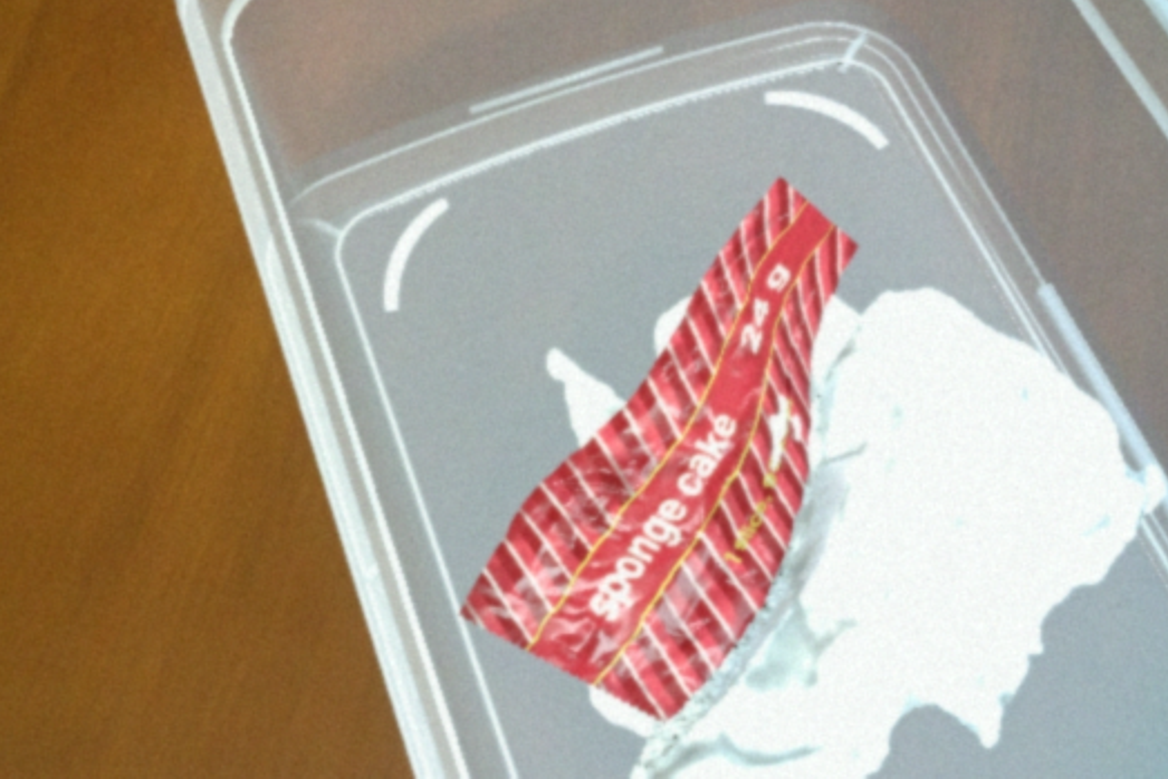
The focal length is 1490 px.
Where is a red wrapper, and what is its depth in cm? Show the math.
Pixel: (590, 594)
Edge pixels: (627, 402), (792, 525)
Size in pixels = sqrt((792 - 627)**2 + (525 - 402)**2) = 206 px
True size ~ 4.6 cm
Distance from the camera = focal length * true size / size in pixels = 1490 * 4.6 / 206 = 33.3 cm
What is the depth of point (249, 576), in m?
0.36
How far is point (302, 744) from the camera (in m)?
0.34
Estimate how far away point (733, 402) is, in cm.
33.7
